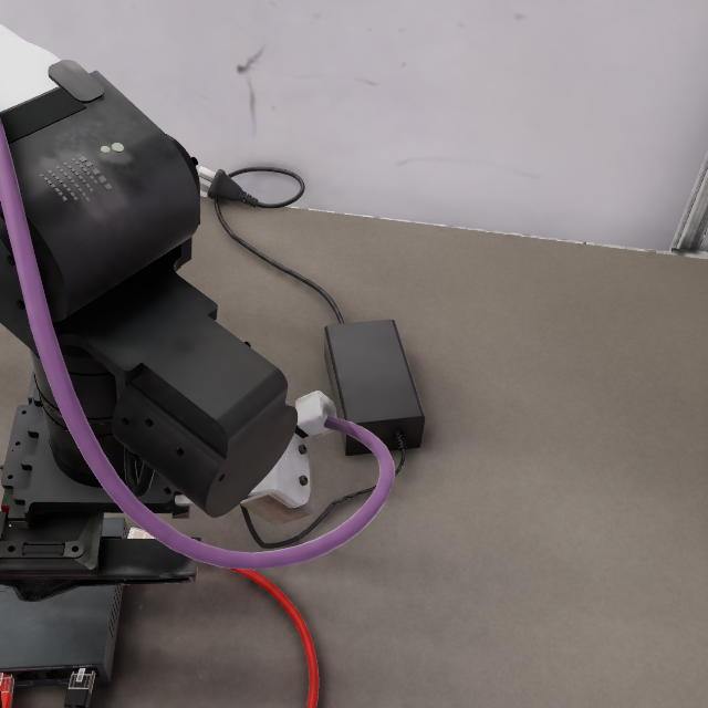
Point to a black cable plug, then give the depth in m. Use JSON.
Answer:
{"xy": [75, 690], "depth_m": 0.469}

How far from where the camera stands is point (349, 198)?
0.905 m

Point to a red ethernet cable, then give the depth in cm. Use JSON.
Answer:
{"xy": [308, 646], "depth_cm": 50.6}

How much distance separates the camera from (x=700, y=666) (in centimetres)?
51.5

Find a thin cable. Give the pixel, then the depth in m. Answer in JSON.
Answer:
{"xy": [283, 543], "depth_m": 0.555}

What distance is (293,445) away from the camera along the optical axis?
44.9 centimetres

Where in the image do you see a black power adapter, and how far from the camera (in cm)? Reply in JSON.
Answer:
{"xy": [389, 385], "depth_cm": 62.2}

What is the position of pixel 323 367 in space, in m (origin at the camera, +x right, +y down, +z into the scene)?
(-0.025, 0.011, 0.686)

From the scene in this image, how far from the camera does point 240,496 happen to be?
35.7 centimetres

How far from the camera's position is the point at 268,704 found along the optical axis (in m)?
0.488

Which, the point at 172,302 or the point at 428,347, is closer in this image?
the point at 172,302

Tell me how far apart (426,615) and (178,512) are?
19.4cm

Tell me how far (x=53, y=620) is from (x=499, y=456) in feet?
1.081

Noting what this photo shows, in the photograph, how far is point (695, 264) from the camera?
31.74 inches

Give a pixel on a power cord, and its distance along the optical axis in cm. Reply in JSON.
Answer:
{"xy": [299, 276], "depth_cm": 74.2}

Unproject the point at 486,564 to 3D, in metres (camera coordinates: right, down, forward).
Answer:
(0.090, 0.143, 0.560)

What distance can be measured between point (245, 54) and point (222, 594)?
0.524 m

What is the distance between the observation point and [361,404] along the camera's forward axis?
1.993ft

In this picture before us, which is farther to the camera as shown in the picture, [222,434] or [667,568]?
[667,568]

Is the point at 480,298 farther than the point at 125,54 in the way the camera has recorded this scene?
No

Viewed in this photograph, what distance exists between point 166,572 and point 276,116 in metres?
0.558

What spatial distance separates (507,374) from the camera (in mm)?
689
